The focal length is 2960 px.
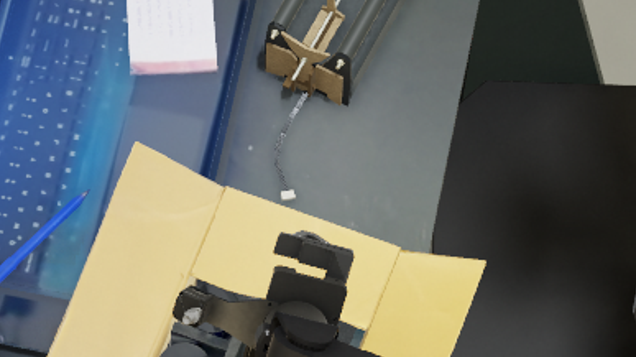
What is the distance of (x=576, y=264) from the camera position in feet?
11.21

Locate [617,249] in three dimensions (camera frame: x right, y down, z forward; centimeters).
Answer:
(34.6, 8.2, 342.7)

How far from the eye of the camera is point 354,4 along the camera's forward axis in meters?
2.91

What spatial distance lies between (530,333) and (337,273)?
0.88 m

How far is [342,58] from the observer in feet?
9.33

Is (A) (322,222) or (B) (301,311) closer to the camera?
(B) (301,311)

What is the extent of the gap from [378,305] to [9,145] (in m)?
0.42

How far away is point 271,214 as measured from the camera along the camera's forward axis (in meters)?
2.73

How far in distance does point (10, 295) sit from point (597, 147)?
3.033 ft

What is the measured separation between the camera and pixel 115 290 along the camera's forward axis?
2.67m

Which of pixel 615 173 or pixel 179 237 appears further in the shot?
pixel 615 173

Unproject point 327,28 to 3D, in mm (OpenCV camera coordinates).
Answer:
(10, -146, 2888)

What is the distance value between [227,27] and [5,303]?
1.174 feet

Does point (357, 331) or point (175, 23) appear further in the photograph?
point (175, 23)

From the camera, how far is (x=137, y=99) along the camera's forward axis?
288.7 cm

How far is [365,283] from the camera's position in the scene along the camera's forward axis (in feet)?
8.86

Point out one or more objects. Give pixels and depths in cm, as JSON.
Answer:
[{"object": "white notepad", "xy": [186, 27], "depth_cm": 291.4}, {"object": "black cable", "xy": [286, 194], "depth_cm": 287.8}]

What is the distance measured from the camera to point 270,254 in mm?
2711
